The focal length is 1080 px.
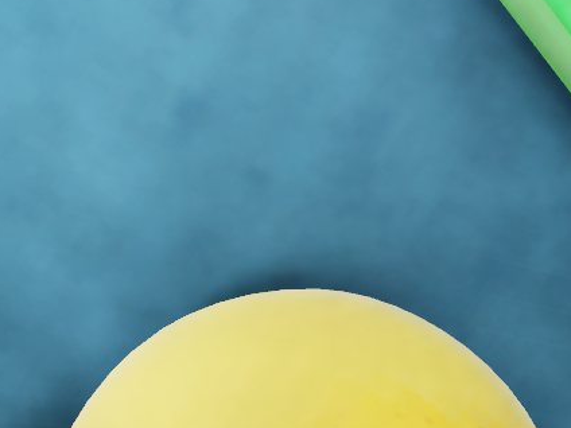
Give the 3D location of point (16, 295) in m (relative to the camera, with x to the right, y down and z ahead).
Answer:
(-0.045, 0.014, 0.181)

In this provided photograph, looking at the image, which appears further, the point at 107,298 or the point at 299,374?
the point at 107,298

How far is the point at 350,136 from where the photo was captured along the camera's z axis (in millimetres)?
174

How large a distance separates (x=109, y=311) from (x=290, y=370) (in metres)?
0.061

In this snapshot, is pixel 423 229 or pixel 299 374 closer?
pixel 299 374

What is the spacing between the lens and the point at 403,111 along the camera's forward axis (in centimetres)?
17.3

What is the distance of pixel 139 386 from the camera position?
5.26 inches

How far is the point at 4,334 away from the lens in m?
0.182

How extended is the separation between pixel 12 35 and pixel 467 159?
7.6 centimetres

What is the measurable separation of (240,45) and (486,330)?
0.204 feet

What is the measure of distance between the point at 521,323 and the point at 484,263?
0.48 inches

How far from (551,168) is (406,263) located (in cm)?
2.8

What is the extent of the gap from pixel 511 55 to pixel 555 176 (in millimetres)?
21

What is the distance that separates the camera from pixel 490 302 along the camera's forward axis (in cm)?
17.8

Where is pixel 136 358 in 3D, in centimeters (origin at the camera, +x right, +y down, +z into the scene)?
(-2.0, 1.9, 14.2)

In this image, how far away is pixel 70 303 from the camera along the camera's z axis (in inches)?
7.13

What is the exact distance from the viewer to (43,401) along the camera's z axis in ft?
0.605

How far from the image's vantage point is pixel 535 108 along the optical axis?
17.2cm

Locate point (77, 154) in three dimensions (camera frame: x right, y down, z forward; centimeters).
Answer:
(-3.4, -1.0, 17.6)

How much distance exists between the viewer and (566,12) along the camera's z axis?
0.135 meters
